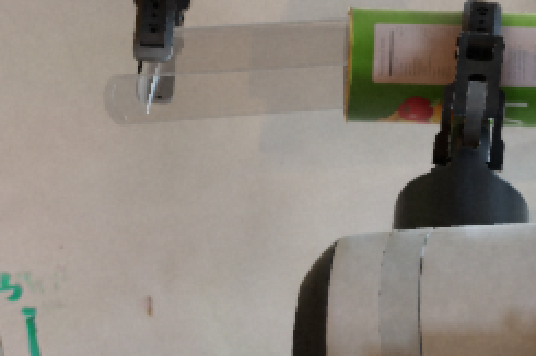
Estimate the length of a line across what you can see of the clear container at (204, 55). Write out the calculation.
Physical size ≈ 13.5 cm
Opposite edges: (109, 79), (347, 61)
Size in pixels = sqrt((347 - 109)^2 + (79 - 61)^2) = 239 px
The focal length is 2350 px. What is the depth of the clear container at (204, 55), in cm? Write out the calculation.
Distance from the camera = focal length * physical size / size in pixels = 2350 * 13.5 / 239 = 132.7 cm
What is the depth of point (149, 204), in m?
1.496
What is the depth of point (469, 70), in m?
1.277
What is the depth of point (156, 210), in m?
1.493
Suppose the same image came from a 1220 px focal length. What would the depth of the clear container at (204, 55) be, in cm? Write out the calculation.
Distance from the camera = focal length * physical size / size in pixels = 1220 * 13.5 / 239 = 68.9 cm
